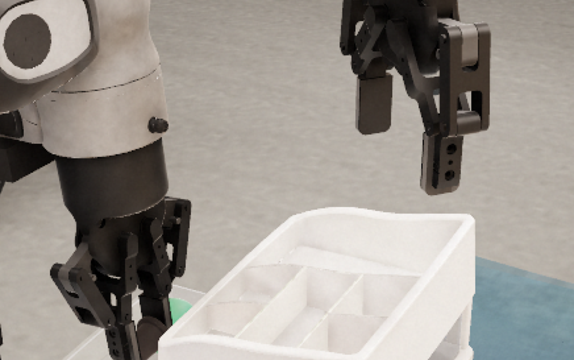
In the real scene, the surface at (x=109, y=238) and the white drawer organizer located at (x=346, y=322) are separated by 176 millimetres, point to point.
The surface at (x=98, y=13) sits 755 millimetres from the camera.
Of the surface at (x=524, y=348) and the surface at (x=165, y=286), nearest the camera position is the surface at (x=165, y=286).
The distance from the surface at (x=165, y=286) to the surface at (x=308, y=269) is 111 millimetres.
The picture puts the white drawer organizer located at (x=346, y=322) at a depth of 792 millimetres.
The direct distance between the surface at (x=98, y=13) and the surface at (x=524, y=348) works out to 605 millimetres.
